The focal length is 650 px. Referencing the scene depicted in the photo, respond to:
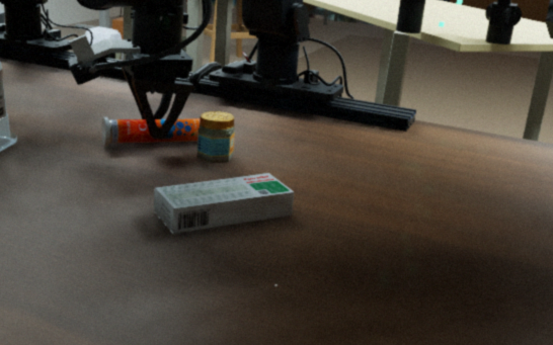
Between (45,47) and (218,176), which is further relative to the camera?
(45,47)

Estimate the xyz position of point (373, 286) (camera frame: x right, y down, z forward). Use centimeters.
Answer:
(7.5, 8.9, 51.9)

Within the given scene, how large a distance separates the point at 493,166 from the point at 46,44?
0.77 m

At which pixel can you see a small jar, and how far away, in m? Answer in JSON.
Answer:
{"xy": [217, 151], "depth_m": 0.738}

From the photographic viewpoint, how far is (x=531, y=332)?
1.573 feet

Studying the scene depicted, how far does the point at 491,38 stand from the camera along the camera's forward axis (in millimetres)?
1811

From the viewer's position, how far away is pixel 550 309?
20.14 inches

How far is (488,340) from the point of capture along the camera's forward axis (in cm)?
46.5

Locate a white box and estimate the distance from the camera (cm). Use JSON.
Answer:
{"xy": [278, 197], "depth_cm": 61.3}

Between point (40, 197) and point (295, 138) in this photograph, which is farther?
point (295, 138)

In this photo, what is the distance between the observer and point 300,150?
2.659ft

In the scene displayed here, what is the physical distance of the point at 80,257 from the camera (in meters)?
0.52

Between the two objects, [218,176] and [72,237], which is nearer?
[72,237]

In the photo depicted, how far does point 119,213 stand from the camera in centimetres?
60.0

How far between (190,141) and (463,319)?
42.2 cm

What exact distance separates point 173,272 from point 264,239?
3.89 inches

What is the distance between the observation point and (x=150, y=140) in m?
0.78

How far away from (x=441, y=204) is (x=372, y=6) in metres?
1.91

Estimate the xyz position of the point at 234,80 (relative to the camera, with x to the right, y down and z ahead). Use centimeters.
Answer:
(-6.4, -13.9, 98.1)
